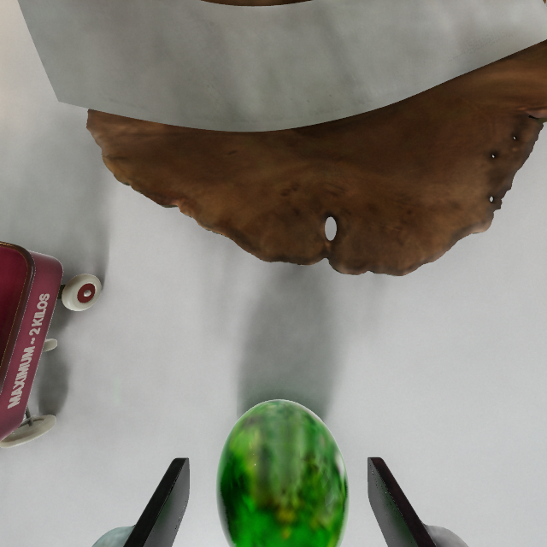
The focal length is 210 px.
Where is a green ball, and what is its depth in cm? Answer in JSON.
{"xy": [273, 447], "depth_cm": 9.3}
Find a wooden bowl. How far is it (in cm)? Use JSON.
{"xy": [405, 155], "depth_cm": 10.1}
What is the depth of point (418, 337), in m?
0.136
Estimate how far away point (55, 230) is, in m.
0.138
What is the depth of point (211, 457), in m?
0.134
